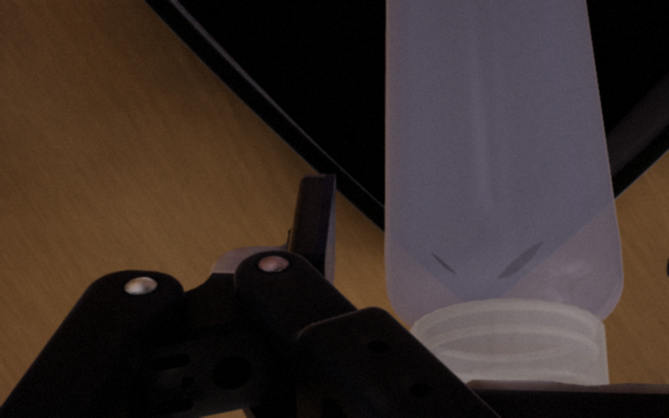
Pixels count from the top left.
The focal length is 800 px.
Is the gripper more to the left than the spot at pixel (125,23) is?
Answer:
no
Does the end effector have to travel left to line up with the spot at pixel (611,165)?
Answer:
no
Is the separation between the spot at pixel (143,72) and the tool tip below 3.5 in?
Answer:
no
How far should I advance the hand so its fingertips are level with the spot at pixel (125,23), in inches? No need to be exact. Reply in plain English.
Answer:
The along-axis distance from the fingertips to the spot at pixel (125,23) works out to 4 in.
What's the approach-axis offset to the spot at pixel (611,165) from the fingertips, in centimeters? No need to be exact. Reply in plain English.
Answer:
The approach-axis offset between the TCP and the spot at pixel (611,165) is 5 cm.
